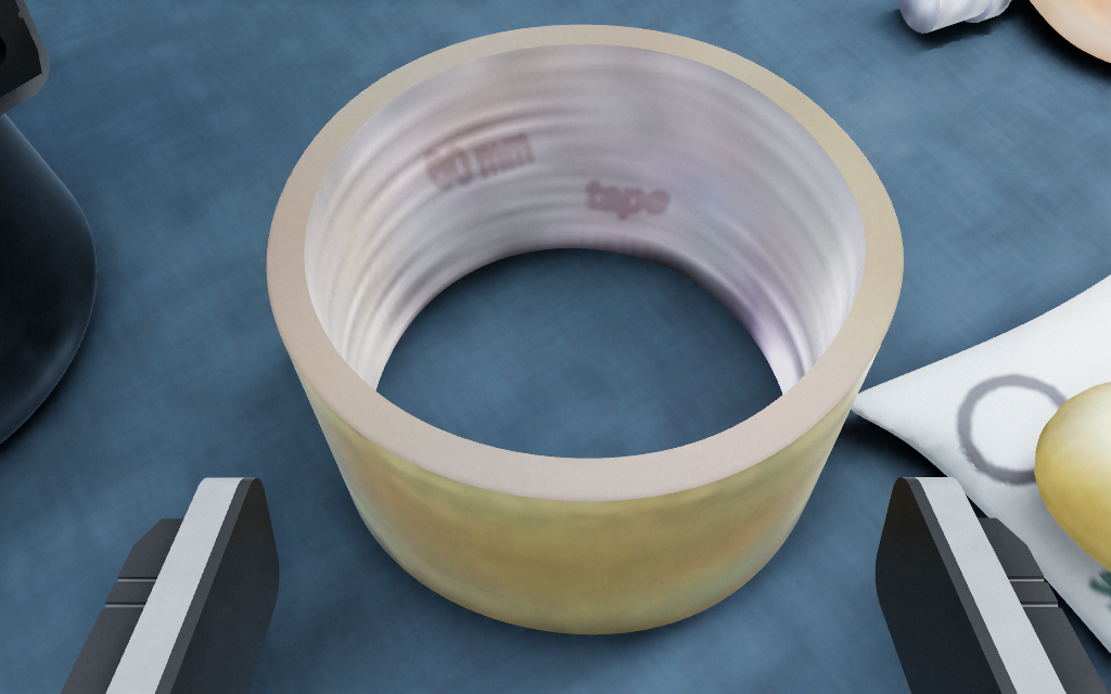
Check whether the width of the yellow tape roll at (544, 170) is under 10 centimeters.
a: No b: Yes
b
